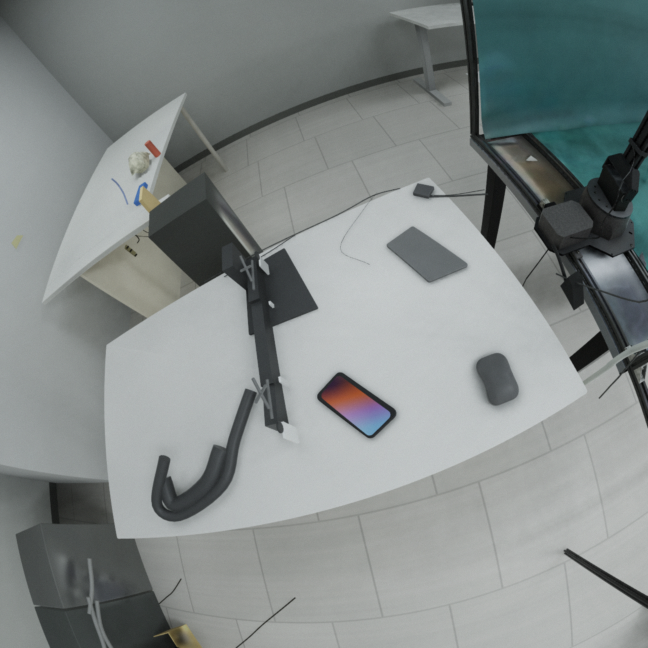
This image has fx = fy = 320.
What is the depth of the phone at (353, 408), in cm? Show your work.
True span ≈ 7.3 cm
Edge pixels: (345, 420), (367, 390)
Span in pixels = √((367 - 345)² + (420 - 390)²) = 37 px
Depth = focal length · true span / span in pixels = 320 · 7.3 / 37 = 63.1 cm
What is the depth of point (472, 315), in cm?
59.3
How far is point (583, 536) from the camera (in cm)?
76.1
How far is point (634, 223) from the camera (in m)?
0.50
